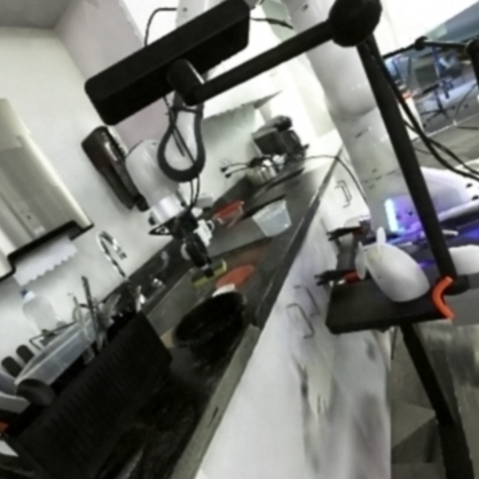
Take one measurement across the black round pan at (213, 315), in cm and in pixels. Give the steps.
True size ~ 16.0 cm
Opposite edges: (177, 347), (246, 301)
Size in pixels = sqrt((246 - 177)**2 + (347 - 301)**2) = 83 px
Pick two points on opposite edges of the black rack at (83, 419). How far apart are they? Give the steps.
True size ~ 12.7 cm
Opposite edges: (65, 368), (125, 430)
Size in pixels = sqrt((125 - 65)**2 + (430 - 368)**2) = 86 px
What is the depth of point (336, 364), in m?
0.940
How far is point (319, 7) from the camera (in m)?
0.614
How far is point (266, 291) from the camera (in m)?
0.712
